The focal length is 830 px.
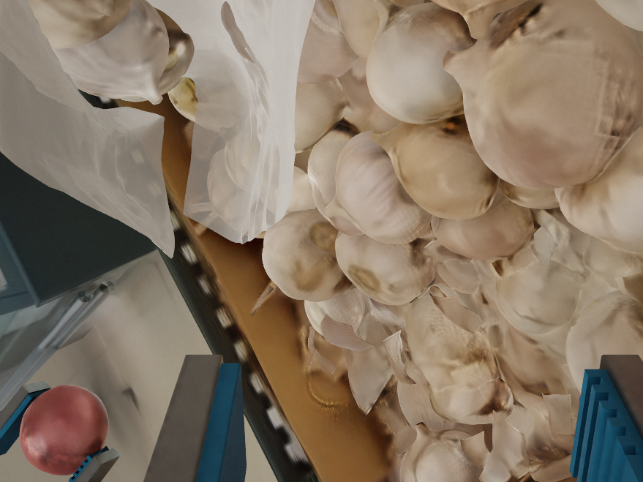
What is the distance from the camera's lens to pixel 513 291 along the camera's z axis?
394 mm

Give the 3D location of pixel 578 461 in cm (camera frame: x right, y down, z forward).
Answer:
(4.2, 3.6, 13.5)

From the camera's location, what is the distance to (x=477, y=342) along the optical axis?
45.3 cm

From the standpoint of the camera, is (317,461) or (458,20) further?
(317,461)

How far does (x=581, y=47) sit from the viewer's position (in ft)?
0.88

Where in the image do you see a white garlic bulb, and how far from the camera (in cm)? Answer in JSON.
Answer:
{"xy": [440, 472], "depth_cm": 46.1}

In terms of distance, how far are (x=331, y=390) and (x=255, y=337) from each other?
60 mm

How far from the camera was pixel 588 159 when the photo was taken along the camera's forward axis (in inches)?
10.93

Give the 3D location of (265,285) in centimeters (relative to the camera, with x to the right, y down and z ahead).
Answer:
(-3.6, 2.9, 53.8)

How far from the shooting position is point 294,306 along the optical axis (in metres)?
0.54

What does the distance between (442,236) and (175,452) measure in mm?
297

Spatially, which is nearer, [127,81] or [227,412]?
[227,412]

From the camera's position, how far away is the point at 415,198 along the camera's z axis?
0.37m

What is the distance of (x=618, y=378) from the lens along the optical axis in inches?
4.92

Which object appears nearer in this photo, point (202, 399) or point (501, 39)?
point (202, 399)

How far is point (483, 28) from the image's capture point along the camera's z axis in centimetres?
28.3

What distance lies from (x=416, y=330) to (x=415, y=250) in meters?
0.05

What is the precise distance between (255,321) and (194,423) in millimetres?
414
